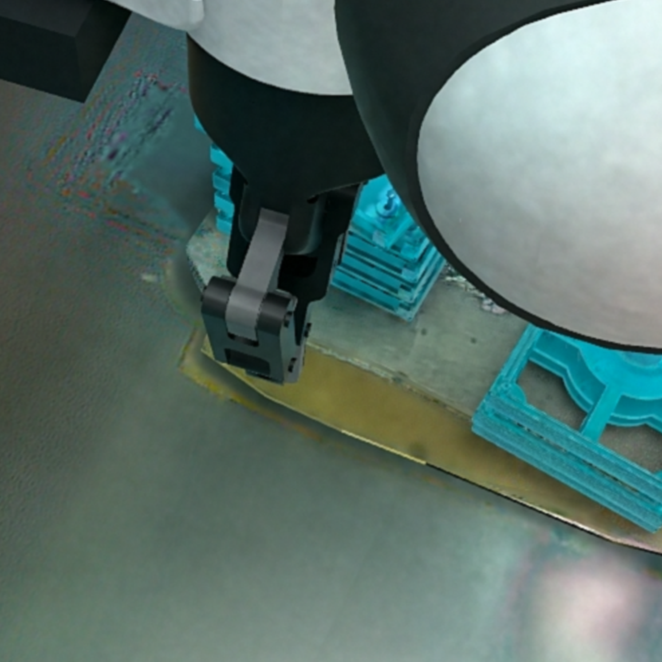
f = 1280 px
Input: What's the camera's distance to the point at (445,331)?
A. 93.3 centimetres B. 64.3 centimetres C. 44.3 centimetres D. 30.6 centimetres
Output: B.
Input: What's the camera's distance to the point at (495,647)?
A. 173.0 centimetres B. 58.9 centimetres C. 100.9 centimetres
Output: B.
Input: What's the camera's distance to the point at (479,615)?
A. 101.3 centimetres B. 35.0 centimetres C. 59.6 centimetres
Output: C.
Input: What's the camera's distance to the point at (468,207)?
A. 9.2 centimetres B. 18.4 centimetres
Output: B.
